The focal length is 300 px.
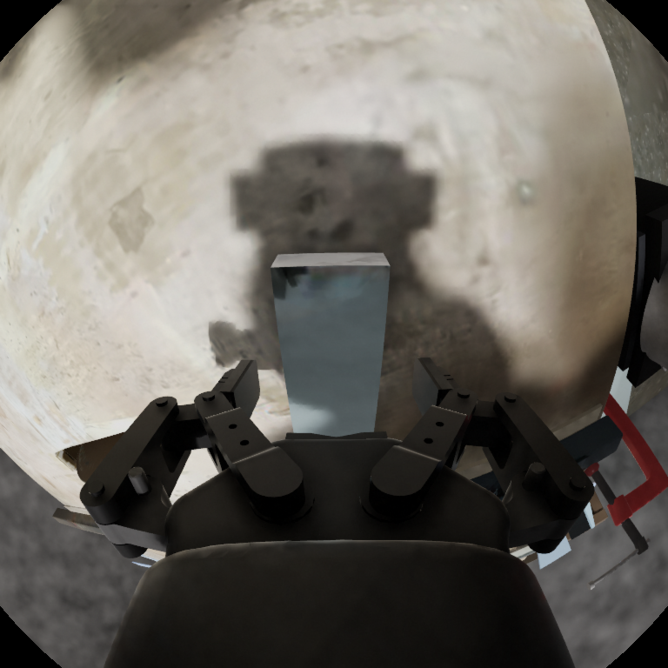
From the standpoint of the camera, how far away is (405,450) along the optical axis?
66mm

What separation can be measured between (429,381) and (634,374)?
0.837 feet

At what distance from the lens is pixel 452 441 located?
71 millimetres

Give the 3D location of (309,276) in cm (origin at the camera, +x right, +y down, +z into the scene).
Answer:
(-1.0, -2.4, 12.4)

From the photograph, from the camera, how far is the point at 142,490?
2.44 inches

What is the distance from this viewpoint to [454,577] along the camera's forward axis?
0.021m

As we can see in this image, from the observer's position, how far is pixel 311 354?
0.146 metres

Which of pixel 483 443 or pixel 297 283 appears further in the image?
pixel 297 283

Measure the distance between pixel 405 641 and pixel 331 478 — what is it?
0.179ft

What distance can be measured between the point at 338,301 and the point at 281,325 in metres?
0.029

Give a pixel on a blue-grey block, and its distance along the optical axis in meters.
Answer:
(321, 349), 0.144 meters

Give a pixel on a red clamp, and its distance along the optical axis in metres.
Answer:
[641,452], 0.176 metres

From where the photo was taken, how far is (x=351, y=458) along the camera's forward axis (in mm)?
75

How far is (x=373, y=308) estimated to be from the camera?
0.433 ft

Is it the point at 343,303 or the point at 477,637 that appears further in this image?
the point at 343,303

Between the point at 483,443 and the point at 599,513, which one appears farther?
the point at 599,513

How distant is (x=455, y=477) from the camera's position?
6.5 centimetres

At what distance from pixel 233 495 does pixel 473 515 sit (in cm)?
5.6

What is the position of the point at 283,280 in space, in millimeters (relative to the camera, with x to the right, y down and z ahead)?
(-22, -23, 125)
